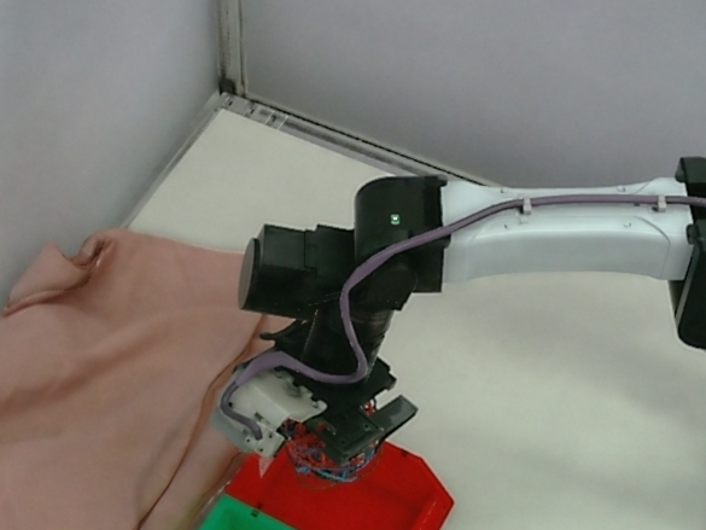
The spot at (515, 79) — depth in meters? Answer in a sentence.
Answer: In this image, the depth of the spot at (515, 79) is roughly 1.51 metres.
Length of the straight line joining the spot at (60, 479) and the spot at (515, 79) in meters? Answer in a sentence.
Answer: The spot at (60, 479) and the spot at (515, 79) sit about 0.65 metres from each other.
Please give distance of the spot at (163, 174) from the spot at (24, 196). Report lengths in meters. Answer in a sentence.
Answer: Taking depth into account, the spot at (163, 174) and the spot at (24, 196) are 0.24 metres apart.
